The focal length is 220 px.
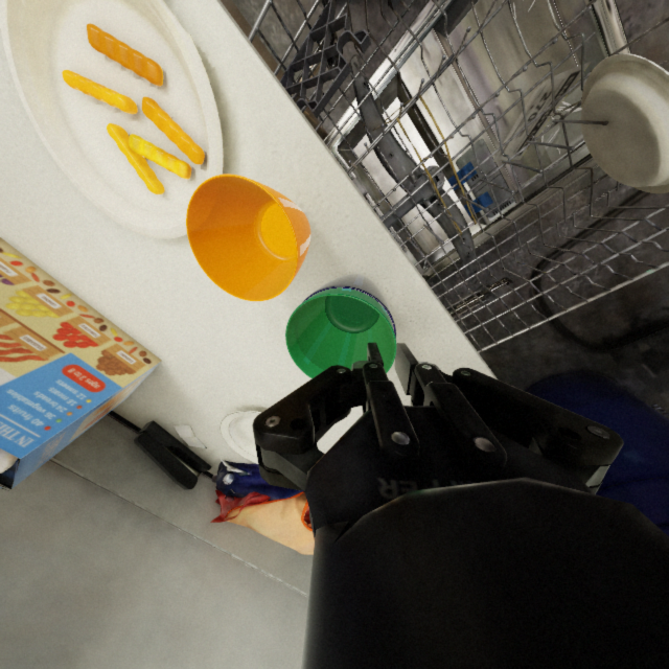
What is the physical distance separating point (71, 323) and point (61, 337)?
23 millimetres

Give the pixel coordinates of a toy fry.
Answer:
(138, 164)

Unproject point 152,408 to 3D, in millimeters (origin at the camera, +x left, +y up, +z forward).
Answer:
(352, -142, 431)

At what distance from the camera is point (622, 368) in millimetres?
1095

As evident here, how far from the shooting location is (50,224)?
260 millimetres

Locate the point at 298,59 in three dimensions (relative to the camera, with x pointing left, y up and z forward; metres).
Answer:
(0.046, 0.349, 0.282)

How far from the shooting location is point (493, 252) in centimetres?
94.6

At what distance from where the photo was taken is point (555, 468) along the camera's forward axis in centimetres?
6.8

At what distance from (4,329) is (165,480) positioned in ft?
1.294

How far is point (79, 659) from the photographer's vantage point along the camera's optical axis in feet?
1.065

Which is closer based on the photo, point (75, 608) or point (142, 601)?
point (75, 608)

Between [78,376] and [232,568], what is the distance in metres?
0.524

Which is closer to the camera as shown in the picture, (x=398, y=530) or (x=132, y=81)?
(x=398, y=530)

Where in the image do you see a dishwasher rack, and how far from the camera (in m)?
[404, 174], 0.428 m

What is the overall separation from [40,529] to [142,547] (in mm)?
154

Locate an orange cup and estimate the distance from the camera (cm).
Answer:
(250, 267), 19.6 cm

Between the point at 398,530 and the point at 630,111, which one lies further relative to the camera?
the point at 630,111

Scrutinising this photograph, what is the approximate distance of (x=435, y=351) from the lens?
0.818ft

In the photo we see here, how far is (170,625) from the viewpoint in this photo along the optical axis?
1.302 ft

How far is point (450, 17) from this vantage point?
529mm
